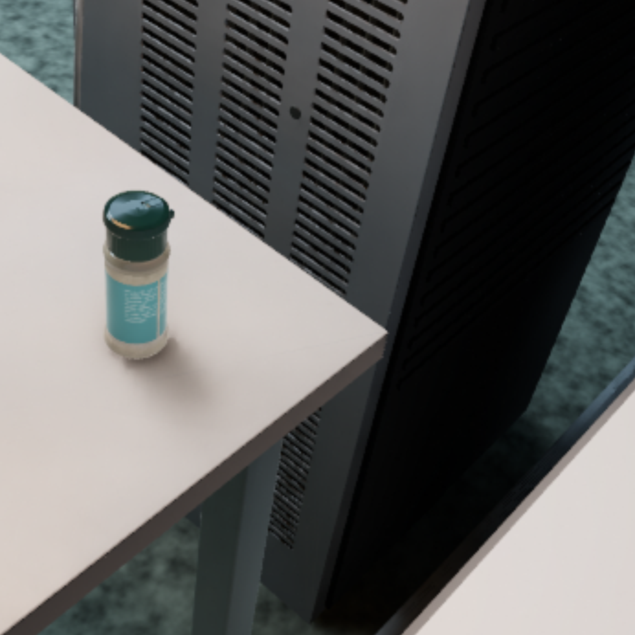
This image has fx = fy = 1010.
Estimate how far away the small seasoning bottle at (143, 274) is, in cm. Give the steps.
Real size ≈ 3.5 cm
Edge pixels: (104, 274), (168, 274)
Size in pixels = 168 - 104 = 64 px
Depth = focal length * real size / size in pixels = 1010 * 3.5 / 64 = 55.2 cm
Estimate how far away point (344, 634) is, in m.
1.314
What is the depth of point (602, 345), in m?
1.779
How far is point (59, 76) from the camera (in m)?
2.115
